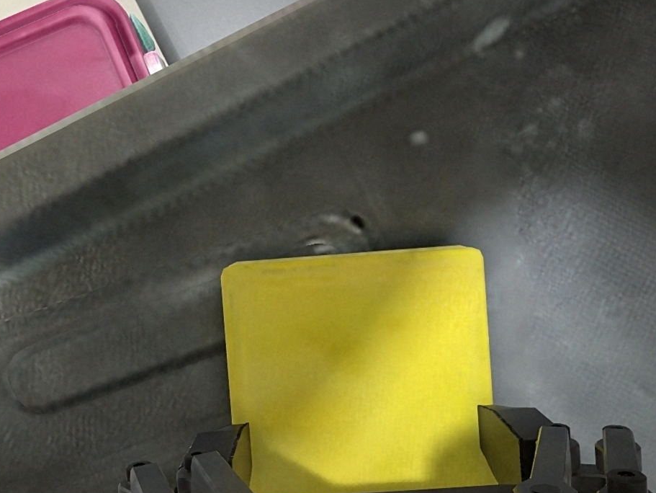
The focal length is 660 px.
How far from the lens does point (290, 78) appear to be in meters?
0.21

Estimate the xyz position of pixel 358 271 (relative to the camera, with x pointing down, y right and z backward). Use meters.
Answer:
(0.008, 0.010, -0.206)

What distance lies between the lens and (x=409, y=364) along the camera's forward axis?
0.21m

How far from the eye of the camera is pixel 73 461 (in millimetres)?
230

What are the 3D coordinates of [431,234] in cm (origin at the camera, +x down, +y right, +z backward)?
(-0.4, 3.6, -23.0)

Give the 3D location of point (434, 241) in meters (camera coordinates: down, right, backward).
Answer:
(-0.002, 0.037, -0.231)

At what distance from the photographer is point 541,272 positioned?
23.2 centimetres

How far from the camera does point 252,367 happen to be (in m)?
0.21

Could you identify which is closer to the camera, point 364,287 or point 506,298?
point 364,287

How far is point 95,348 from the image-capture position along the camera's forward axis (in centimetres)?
22.6

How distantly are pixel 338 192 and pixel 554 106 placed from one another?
8.1 cm

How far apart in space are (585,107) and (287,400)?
0.470 feet

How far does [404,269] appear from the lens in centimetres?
20.6

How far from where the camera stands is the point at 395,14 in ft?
0.68

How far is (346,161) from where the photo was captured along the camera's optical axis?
0.23 metres

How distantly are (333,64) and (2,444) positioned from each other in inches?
6.78

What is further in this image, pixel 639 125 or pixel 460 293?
pixel 639 125

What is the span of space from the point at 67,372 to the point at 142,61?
55.5 cm

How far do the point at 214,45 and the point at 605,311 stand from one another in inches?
6.37

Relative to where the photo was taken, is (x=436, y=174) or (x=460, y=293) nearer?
(x=460, y=293)

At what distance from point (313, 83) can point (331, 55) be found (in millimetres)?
11
